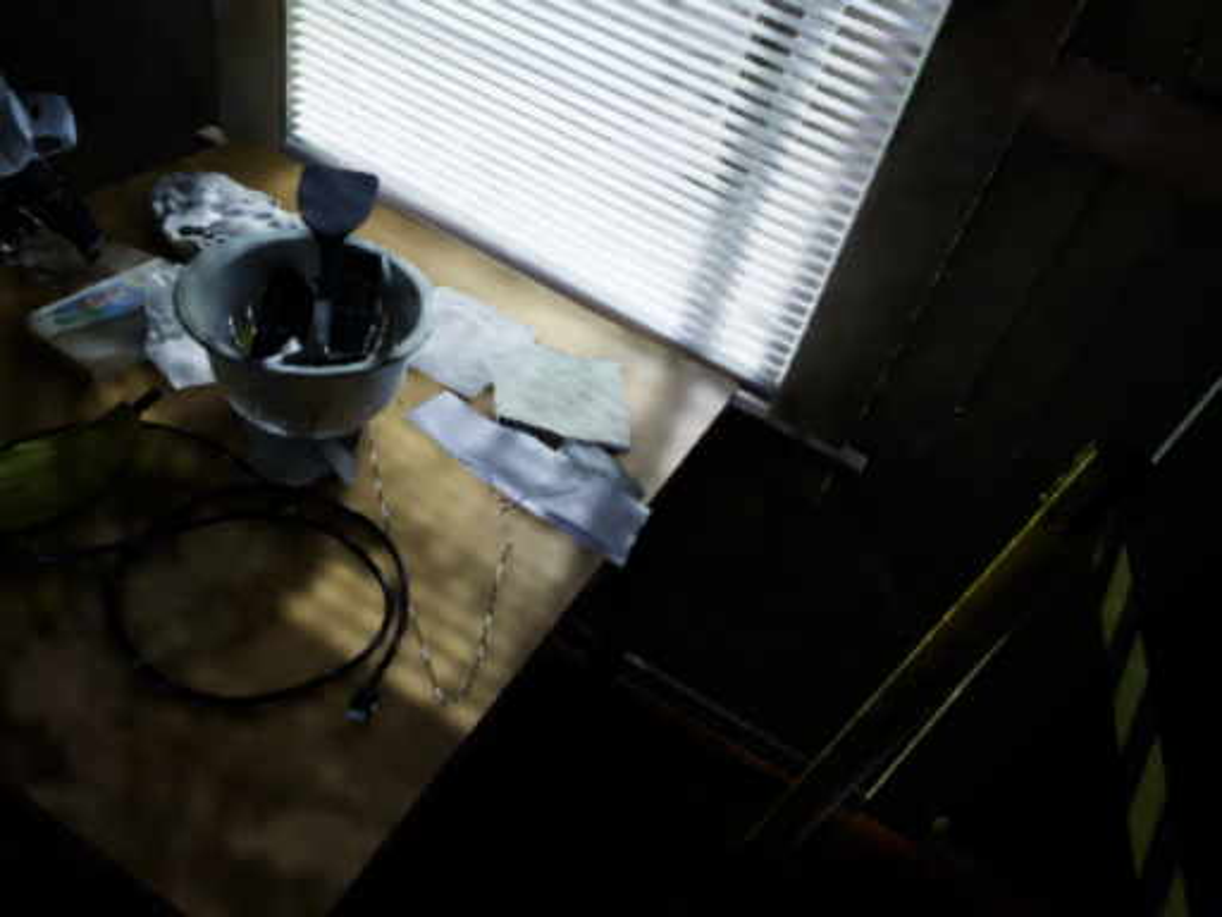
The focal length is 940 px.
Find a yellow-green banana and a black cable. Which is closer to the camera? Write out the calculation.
Yellow-green banana: pixel (82, 454), depth ≈ 91.9 cm
Black cable: pixel (359, 712), depth ≈ 82.8 cm
Comparison: 82.8 < 91.9
Answer: black cable
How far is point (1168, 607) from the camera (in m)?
1.244
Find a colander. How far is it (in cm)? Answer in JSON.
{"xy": [235, 266], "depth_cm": 103.7}
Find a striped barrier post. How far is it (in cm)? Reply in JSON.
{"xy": [1132, 691], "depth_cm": 75.0}
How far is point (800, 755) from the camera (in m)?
1.736
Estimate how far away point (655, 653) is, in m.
1.779
